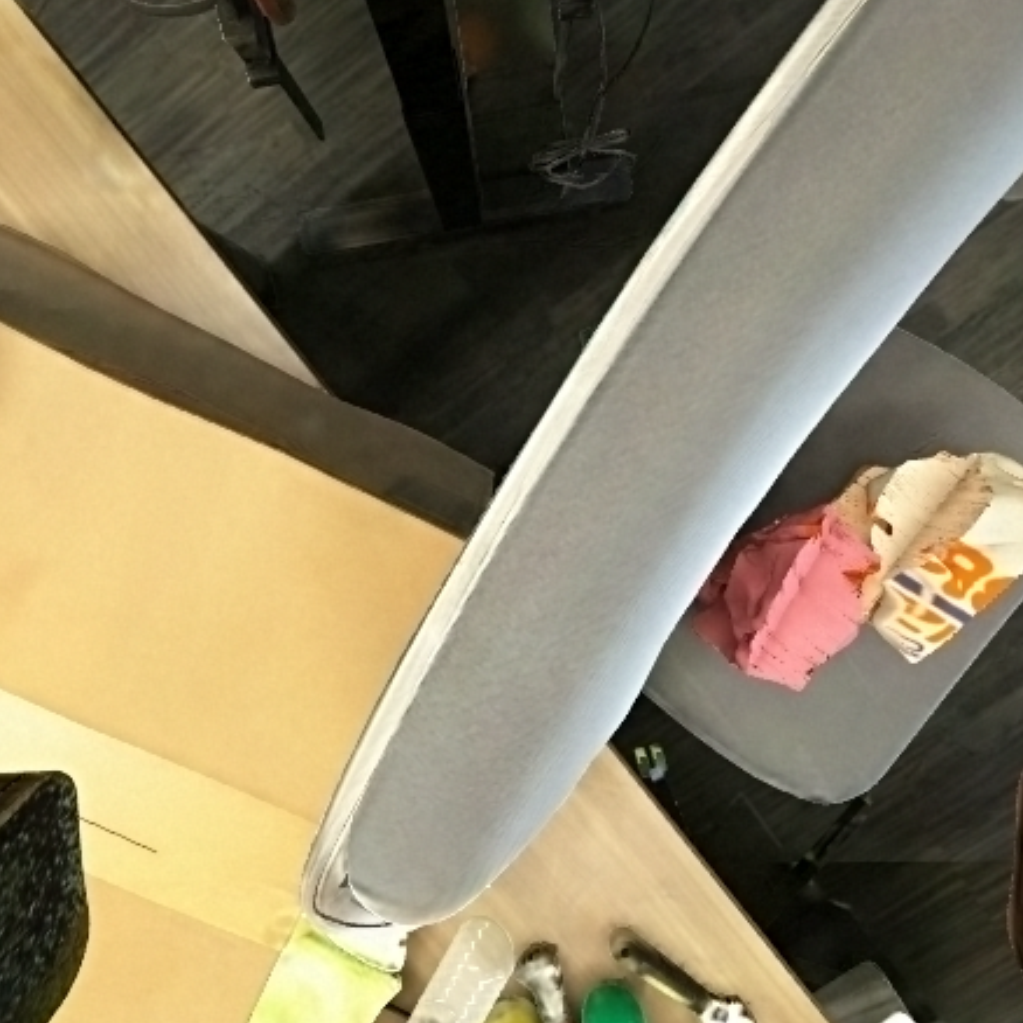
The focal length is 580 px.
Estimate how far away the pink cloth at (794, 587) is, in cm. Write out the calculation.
Physical span: about 17.5 cm
Edges: (726, 656), (852, 530)
Apparent span = sqrt((852 - 726)^2 + (656 - 530)^2) = 178 px
Distance from the camera = focal length * physical span / apparent span = 580 * 17.5 / 178 = 57.0 cm
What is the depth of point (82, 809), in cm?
26.0
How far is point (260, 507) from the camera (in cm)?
24.5
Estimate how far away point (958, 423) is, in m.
0.618
